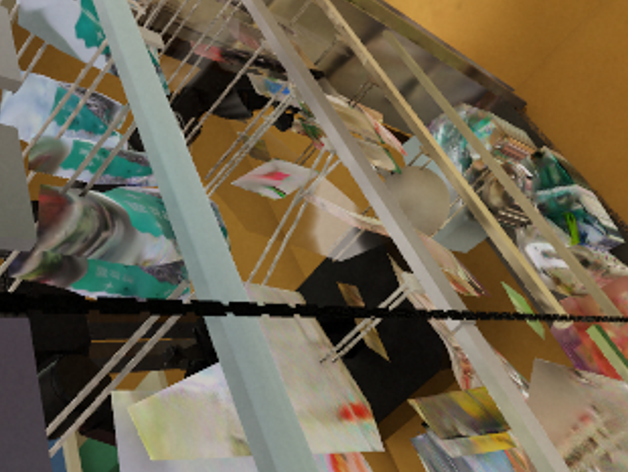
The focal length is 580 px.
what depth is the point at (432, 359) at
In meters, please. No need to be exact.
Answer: 1.8
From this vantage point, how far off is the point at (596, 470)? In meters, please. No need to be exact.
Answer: 0.9
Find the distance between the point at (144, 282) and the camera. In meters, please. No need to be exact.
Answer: 0.7
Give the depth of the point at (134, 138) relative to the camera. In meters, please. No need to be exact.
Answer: 1.3
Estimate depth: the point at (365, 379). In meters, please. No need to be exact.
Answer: 2.0
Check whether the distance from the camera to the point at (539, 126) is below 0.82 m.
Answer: No.
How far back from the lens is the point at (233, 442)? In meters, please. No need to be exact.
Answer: 0.5
